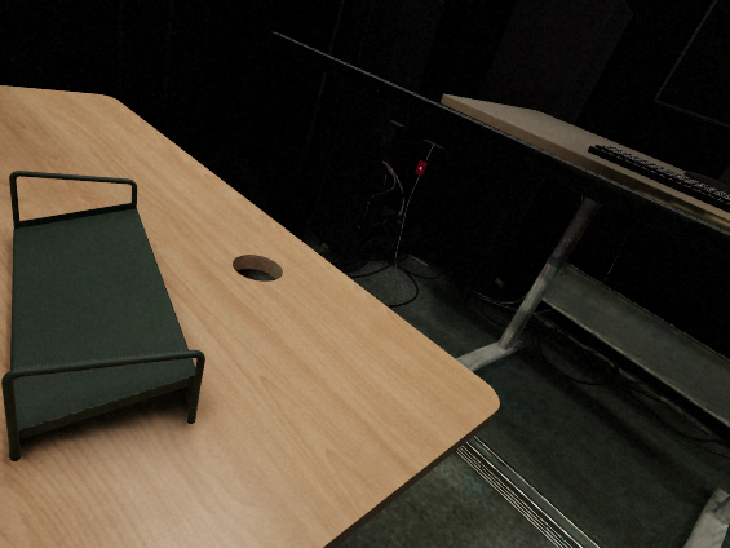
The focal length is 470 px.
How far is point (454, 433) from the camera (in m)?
0.347
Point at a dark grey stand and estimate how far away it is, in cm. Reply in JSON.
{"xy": [91, 334], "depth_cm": 29.6}
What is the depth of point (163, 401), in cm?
29.7
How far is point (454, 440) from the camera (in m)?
0.341
